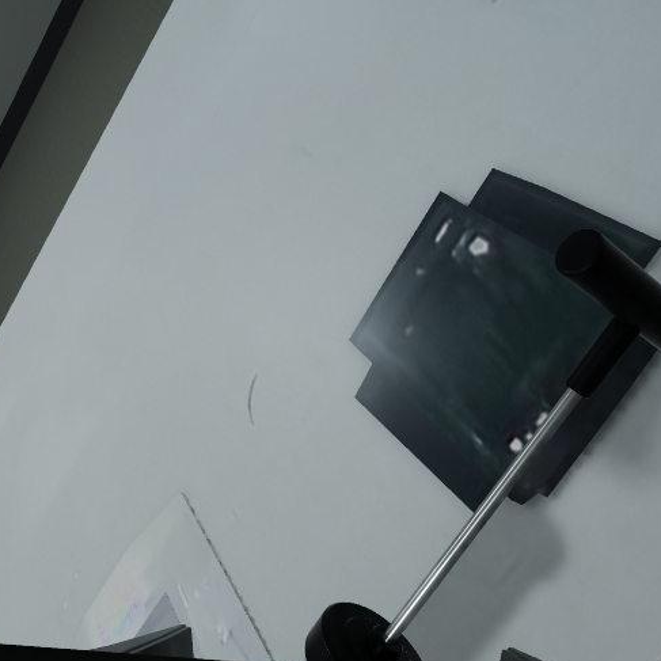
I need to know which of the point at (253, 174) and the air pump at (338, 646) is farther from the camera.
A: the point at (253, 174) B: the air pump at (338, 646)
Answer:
A: the point at (253, 174)
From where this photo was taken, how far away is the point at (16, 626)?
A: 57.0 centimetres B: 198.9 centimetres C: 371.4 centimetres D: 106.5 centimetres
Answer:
A: 57.0 centimetres
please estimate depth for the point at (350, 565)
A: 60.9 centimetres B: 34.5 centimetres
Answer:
B: 34.5 centimetres
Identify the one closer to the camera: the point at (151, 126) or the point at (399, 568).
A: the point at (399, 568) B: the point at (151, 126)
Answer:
A: the point at (399, 568)
